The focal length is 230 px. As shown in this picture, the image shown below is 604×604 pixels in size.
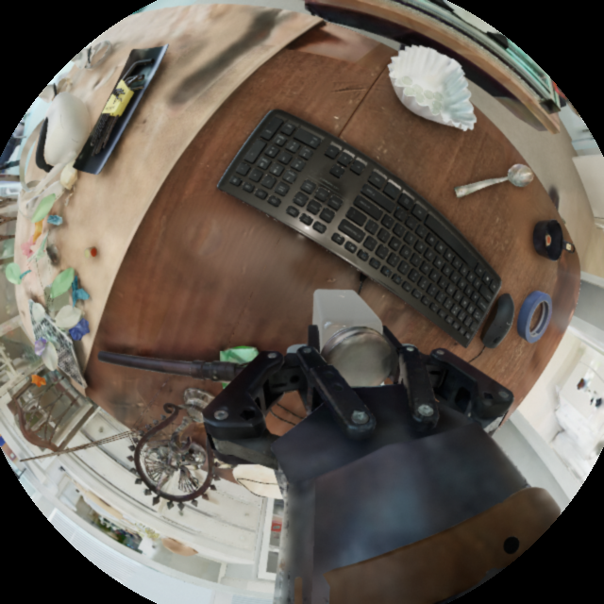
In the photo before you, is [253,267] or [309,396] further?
[253,267]

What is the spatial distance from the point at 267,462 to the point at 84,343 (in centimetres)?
57.0

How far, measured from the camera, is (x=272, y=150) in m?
0.243

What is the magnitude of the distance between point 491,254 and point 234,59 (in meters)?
0.522

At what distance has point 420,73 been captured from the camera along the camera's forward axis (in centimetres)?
20.0

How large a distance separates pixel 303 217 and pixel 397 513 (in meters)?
0.277

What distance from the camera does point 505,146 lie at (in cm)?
22.9

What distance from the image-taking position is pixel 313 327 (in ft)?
0.526

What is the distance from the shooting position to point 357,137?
9.94 inches

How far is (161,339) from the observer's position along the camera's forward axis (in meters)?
0.349

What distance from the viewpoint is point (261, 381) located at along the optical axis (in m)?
0.099

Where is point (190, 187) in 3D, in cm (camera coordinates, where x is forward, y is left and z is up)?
(27.6, 16.0, 16.5)

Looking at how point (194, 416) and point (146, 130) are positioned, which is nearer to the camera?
point (146, 130)

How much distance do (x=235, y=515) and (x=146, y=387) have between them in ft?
4.738

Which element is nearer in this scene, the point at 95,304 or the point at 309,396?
the point at 309,396

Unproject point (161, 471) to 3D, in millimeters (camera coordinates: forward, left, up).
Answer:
(222, 199, -241)

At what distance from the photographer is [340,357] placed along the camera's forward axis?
0.126 m
